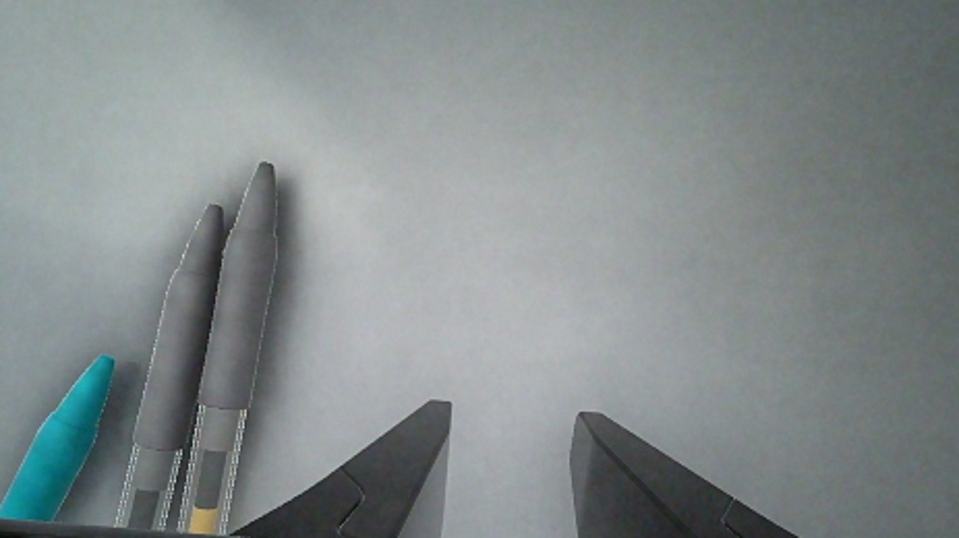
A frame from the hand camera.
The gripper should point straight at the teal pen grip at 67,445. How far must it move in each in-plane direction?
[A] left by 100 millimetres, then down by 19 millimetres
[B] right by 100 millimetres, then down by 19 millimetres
A
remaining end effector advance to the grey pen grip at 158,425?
25 millimetres
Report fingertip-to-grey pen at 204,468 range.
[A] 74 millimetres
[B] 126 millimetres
A
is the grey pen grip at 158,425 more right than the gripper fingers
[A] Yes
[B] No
B
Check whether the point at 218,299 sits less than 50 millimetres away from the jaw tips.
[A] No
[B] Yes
A
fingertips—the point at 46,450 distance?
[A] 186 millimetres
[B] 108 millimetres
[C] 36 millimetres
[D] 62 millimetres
B
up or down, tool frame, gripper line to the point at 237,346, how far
up by 3 millimetres
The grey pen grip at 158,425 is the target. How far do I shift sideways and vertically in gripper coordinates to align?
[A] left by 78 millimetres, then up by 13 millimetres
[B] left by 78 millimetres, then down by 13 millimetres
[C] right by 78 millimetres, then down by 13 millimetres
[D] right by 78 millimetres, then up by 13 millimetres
B
